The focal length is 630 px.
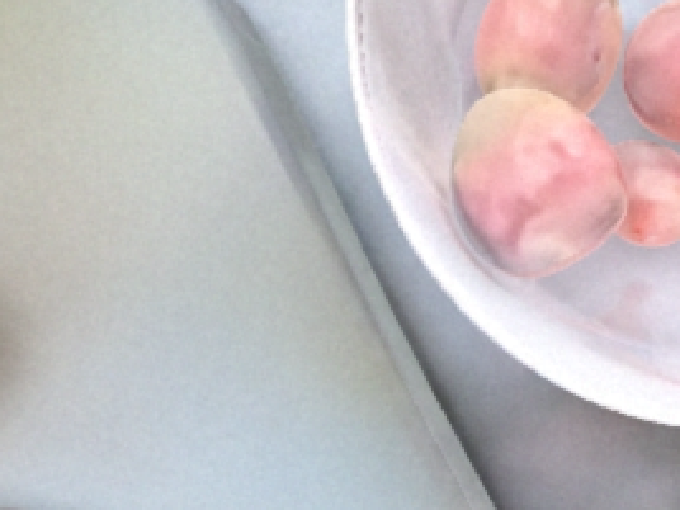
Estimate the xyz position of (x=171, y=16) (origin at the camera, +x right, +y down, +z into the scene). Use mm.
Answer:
(-41, -68, 234)

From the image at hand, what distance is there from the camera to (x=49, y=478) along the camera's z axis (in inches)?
9.69

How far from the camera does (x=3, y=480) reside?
0.823ft

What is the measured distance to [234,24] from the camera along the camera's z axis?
233mm

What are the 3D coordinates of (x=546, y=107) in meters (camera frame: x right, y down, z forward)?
(0.055, -0.039, 0.167)

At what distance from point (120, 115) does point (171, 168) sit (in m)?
0.02

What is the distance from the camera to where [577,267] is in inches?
8.40

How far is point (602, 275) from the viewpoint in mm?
210

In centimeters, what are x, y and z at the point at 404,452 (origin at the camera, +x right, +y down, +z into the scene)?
(2.2, 6.5, 20.7)

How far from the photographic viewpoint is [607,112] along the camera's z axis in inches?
8.33

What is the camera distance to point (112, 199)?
0.786 ft

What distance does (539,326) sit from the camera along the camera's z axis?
0.17m

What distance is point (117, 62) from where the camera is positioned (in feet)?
0.79

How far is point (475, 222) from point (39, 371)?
153 mm
